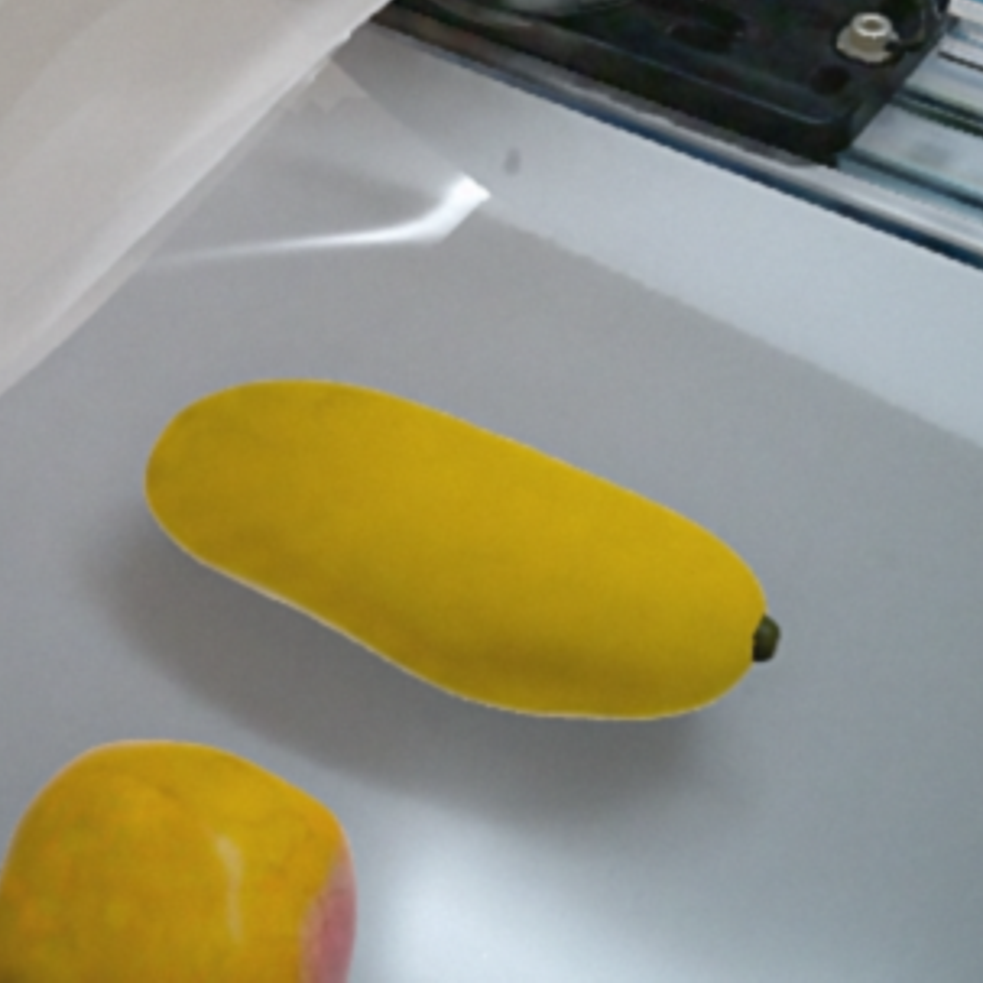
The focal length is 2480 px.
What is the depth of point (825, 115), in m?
0.590
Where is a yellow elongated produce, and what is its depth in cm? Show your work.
Pixel: (296, 485)
Opposite edges: (164, 428), (742, 679)
Apparent size = √((742 − 164)² + (679 − 428)²) = 630 px
True size ≈ 12.3 cm
Depth = focal length × true size / apparent size = 2480 × 12.3 / 630 = 48.4 cm
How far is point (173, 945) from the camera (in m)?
0.373
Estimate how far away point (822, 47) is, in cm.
61.0
